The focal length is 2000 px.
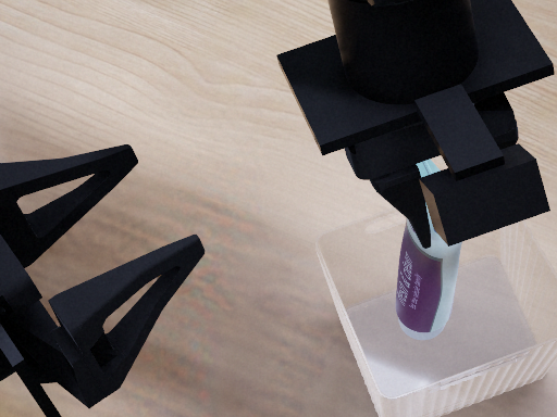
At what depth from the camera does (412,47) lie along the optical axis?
0.801 meters

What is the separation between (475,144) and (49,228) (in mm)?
259

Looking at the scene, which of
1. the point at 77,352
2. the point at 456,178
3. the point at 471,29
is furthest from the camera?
the point at 77,352

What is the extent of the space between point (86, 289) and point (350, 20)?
0.174 metres

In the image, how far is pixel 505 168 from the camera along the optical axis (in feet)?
2.511

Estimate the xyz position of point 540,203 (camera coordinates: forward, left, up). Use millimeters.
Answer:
(771, -101, 2)

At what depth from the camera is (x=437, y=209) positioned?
2.507ft

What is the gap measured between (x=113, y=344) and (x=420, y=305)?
170 mm

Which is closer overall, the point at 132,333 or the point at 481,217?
the point at 481,217

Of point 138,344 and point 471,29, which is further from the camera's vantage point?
point 138,344

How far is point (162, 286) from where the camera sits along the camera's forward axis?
908 millimetres

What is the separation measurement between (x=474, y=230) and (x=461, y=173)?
0.075 ft

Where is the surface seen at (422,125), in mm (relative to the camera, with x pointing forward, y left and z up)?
(827, -60, 34)

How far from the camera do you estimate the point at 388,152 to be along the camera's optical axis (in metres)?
0.829

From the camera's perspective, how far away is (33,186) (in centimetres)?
92.0

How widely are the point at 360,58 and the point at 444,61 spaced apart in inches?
1.34

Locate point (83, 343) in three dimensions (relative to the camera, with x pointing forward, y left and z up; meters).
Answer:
(0.869, 0.085, -0.059)

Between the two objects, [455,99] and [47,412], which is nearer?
[455,99]

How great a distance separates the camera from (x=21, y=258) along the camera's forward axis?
95.6cm

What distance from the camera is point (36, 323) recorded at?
0.920 m

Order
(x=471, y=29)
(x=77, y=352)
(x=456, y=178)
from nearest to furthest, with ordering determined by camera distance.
1. (x=456, y=178)
2. (x=471, y=29)
3. (x=77, y=352)

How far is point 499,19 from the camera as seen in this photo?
849 millimetres

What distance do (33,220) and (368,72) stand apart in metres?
0.218
